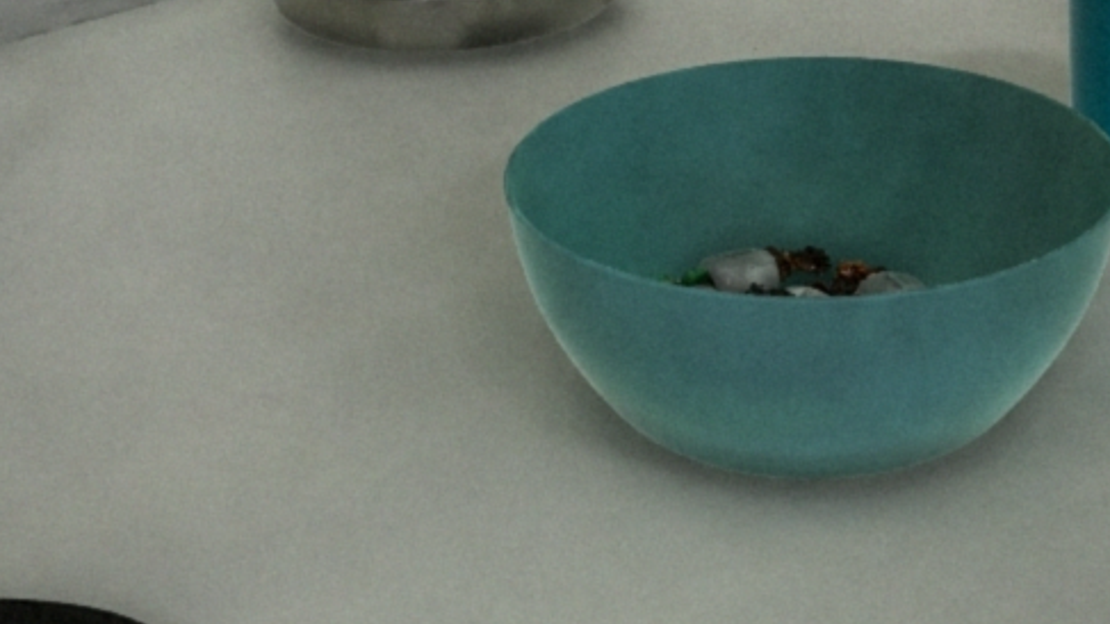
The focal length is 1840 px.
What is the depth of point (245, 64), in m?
0.79
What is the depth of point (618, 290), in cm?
45.5
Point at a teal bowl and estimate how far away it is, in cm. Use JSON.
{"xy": [1042, 178], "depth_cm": 55.0}
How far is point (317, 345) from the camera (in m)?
0.57
